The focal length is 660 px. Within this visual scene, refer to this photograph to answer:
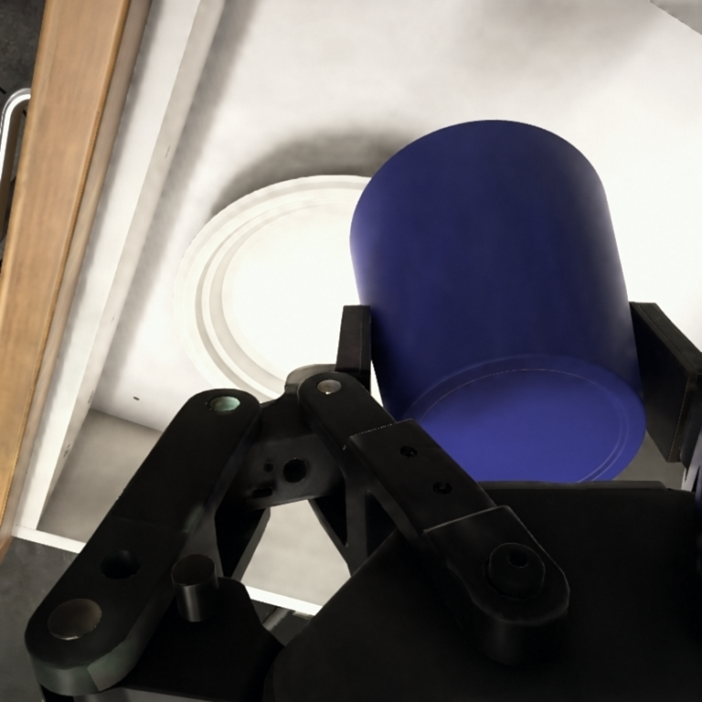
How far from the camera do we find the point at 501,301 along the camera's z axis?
0.13 metres

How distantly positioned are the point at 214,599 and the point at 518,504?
0.05 m

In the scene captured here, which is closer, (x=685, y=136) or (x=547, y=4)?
(x=547, y=4)

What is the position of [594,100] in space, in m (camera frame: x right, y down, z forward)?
(0.109, -0.112, 0.295)

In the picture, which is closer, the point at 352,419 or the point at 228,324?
the point at 352,419

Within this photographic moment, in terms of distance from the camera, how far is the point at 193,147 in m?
0.32

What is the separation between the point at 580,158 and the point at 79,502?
0.35 metres

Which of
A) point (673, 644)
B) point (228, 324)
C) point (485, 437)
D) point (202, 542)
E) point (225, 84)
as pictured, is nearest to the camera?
point (673, 644)

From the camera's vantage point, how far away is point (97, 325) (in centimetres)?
27.0

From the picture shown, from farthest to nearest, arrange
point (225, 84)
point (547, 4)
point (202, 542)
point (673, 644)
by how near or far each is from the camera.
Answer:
point (225, 84) > point (547, 4) > point (202, 542) > point (673, 644)

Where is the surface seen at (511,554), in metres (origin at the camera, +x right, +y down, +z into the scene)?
(0.018, 0.023, 0.076)

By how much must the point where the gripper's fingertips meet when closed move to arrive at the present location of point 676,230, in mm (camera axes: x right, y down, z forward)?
(131, -56, 166)

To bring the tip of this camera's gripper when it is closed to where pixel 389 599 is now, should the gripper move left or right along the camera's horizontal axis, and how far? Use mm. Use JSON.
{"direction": "left", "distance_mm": 31}

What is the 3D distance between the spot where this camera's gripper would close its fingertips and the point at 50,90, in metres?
0.13

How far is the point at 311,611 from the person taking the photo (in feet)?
1.42

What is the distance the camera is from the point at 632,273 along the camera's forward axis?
0.36 m

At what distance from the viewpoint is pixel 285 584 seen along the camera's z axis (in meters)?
0.43

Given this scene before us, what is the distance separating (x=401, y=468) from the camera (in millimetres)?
96

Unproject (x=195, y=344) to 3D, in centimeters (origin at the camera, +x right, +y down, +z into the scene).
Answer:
(-8.5, -0.4, 36.1)

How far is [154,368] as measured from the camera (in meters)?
0.42

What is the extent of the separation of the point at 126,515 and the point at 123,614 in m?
0.02

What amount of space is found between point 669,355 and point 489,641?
8.7 cm

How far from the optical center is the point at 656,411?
0.471 ft

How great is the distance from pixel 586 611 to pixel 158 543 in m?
0.06

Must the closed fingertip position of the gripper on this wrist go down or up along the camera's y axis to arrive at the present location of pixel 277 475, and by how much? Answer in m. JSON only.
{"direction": "down", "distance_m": 0.029}

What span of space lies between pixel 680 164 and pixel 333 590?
1.064 feet
